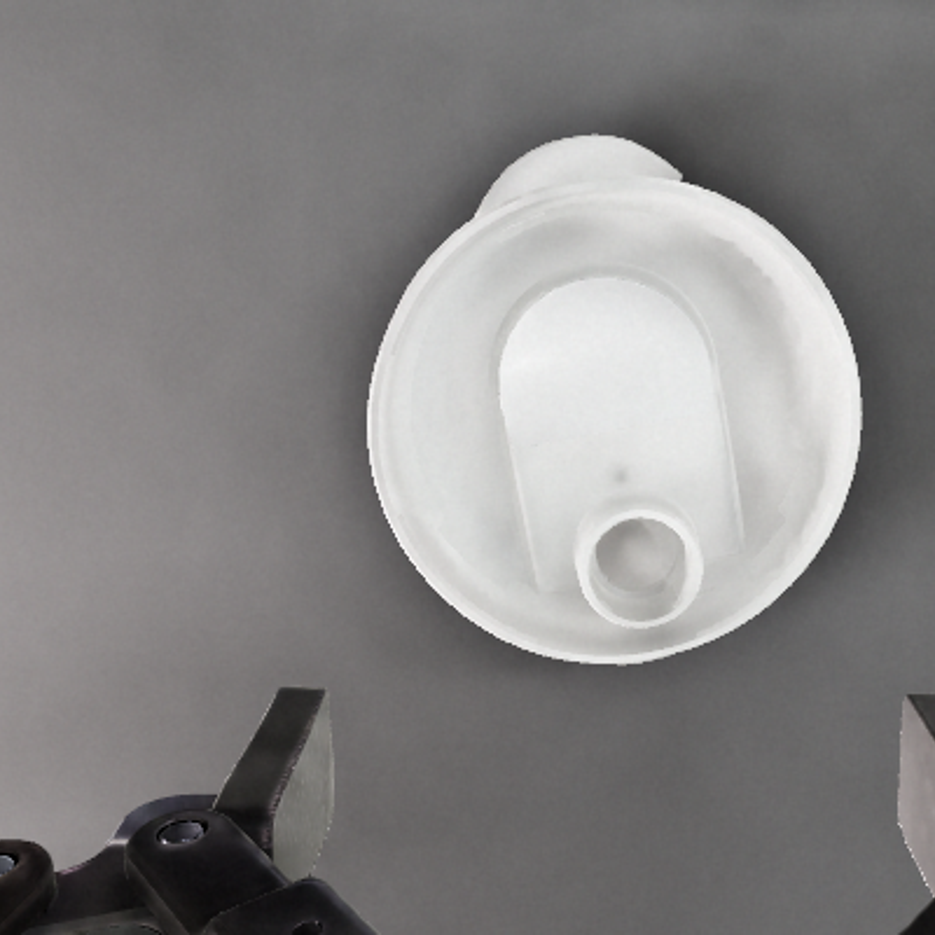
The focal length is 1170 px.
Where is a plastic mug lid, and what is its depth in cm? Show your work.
Position in the image: (632, 431)
Edge pixels: (477, 623), (750, 212)
Apparent span = √((750 - 477)² + (623 - 212)²) = 493 px
Real span ≈ 8.6 cm
Depth = focal length × real span / apparent span = 1170 × 8.6 / 493 = 20.4 cm
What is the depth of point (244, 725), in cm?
24.0
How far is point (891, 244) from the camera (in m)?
0.217
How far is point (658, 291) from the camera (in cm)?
20.8
